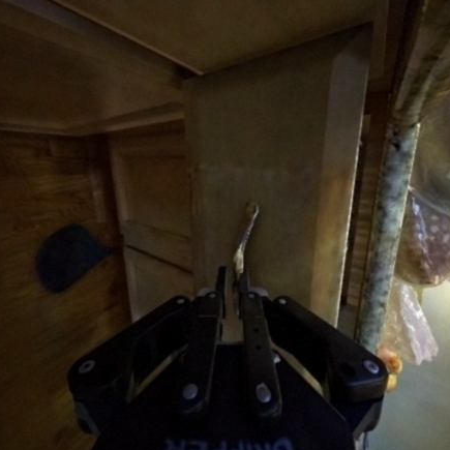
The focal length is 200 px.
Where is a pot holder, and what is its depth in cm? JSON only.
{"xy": [59, 271], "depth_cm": 70.0}
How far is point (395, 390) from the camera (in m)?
0.924
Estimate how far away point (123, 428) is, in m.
0.065
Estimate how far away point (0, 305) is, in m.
0.603
